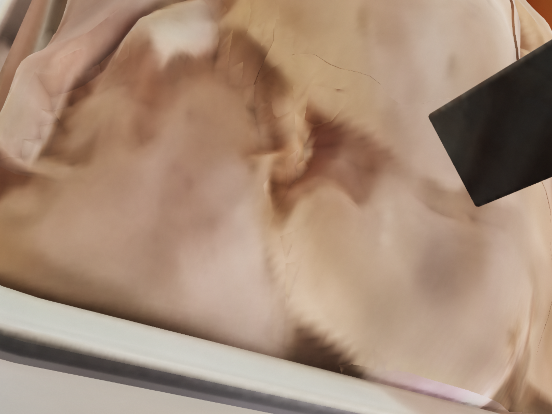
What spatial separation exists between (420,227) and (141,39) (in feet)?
0.346

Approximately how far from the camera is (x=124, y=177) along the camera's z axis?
0.174m

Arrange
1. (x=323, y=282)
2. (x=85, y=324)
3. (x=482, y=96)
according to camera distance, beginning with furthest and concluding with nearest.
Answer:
1. (x=323, y=282)
2. (x=85, y=324)
3. (x=482, y=96)

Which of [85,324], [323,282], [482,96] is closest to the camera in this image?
[482,96]

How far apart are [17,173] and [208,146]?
56 millimetres

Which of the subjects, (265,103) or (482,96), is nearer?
(482,96)

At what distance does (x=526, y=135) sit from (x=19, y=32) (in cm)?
17.0

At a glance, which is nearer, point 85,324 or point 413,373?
point 85,324

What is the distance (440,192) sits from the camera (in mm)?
194

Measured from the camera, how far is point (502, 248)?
0.195 metres

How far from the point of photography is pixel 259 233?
179 millimetres

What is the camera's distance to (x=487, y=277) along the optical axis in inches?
7.56

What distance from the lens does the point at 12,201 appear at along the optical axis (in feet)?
0.559

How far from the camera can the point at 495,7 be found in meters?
0.218

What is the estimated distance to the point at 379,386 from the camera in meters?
0.188

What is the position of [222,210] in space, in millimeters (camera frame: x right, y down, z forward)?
(-16, 1, 178)

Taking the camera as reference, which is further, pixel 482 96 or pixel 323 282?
pixel 323 282

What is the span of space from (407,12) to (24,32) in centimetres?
13.6

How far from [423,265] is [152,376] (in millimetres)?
88

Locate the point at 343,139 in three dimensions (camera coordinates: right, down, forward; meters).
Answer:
(0.022, -0.022, 0.192)

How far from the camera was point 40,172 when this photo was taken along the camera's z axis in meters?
0.175

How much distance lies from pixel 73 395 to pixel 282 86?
11.7cm

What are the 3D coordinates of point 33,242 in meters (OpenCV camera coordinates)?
(-0.067, 0.010, 0.166)
